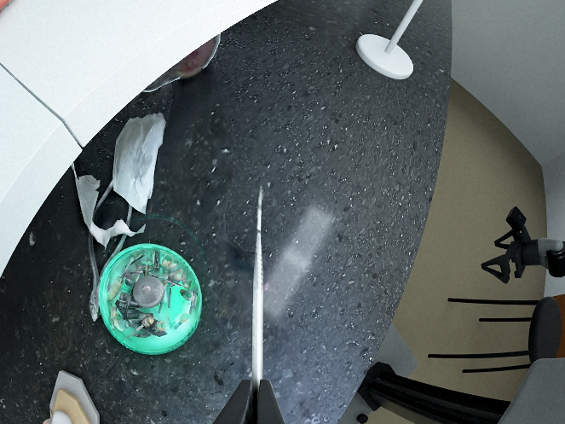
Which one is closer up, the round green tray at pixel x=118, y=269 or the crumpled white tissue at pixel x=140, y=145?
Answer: Checking the round green tray at pixel x=118, y=269 against the crumpled white tissue at pixel x=140, y=145, the one with less depth is the round green tray.
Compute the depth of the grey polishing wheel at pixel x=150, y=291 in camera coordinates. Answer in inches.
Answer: Relative to the camera, the grey polishing wheel at pixel x=150, y=291 sits at a depth of 9 inches.
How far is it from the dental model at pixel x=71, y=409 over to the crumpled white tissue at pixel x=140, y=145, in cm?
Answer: The straight-line distance between the dental model at pixel x=71, y=409 and the crumpled white tissue at pixel x=140, y=145 is 33 centimeters.
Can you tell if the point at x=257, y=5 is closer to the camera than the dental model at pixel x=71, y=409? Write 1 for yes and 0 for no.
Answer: 1
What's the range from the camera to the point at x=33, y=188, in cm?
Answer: The point at x=33, y=188 has a depth from the camera of 5 centimeters.
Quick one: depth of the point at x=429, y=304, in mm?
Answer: Seen from the camera, the point at x=429, y=304 lies at a depth of 1255 millimeters.
